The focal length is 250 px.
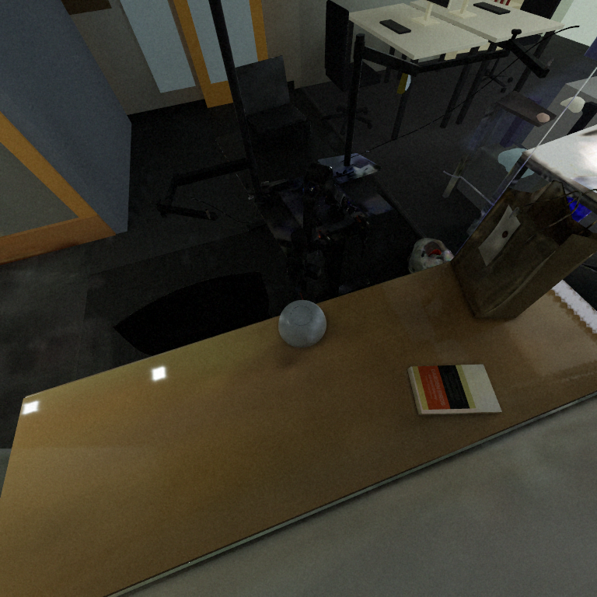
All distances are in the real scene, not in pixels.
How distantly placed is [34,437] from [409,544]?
1.010 meters

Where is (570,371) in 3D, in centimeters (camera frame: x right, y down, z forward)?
(81.3, 21.9, 73.9)

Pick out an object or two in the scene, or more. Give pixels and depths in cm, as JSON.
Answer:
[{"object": "bowl", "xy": [297, 317], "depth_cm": 80.0}, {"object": "book", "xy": [437, 386], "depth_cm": 70.8}, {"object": "brown paper bag", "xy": [517, 273], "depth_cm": 66.3}]

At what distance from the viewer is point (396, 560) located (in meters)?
0.308

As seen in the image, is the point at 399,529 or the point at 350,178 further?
the point at 350,178

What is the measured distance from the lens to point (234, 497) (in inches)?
24.88

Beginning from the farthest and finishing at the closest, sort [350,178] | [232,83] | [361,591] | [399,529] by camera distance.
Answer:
[350,178], [232,83], [399,529], [361,591]

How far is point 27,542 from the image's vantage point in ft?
2.000

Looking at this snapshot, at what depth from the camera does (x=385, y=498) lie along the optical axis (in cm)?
54.9

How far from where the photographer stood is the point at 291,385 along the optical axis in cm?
76.2

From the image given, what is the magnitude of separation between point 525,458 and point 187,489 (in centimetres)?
76.8

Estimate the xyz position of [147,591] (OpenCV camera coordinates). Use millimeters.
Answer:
(-333, 645, 546)

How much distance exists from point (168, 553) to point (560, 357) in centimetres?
120.6

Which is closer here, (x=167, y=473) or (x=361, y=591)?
(x=361, y=591)

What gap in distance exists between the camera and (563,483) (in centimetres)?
33.7

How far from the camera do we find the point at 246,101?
1.532 meters

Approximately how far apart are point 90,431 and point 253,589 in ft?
2.138

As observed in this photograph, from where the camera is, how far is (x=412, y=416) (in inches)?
27.67
